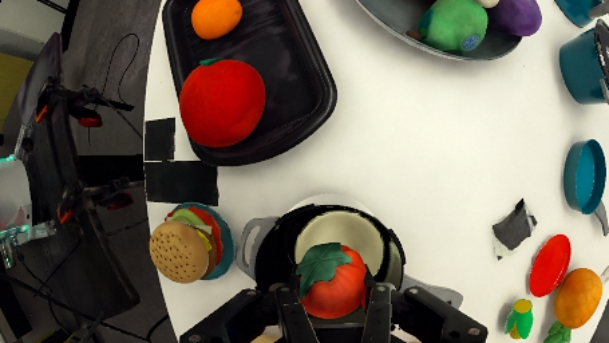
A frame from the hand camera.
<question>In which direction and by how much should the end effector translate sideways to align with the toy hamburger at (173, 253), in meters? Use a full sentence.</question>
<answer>With respect to the gripper tips, the lateral displacement of the toy hamburger at (173, 253) is 0.140 meters to the left.</answer>
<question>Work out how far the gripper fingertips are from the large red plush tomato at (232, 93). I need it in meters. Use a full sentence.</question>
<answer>Measured at the fingertips, my distance to the large red plush tomato at (232, 93) is 0.156 meters.</answer>
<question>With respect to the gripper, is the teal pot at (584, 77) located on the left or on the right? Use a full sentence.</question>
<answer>Compared with the jaws, the teal pot at (584, 77) is off to the right.</answer>
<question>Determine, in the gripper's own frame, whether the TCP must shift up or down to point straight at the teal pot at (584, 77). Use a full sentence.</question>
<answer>In the gripper frame, the vertical direction toward the teal pot at (584, 77) is up.</answer>
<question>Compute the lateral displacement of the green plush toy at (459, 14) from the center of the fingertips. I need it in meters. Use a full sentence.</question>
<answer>The side offset from the fingertips to the green plush toy at (459, 14) works out to 0.127 meters to the right.</answer>
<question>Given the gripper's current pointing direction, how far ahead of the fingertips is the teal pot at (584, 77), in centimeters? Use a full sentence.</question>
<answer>To be level with the teal pot at (584, 77), the gripper must still advance 2.0 centimeters.</answer>
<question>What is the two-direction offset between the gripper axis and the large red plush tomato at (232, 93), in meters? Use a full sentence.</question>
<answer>To center the large red plush tomato at (232, 93) on the tool axis, the gripper moves 0.074 meters to the left and 0.138 meters up.</answer>
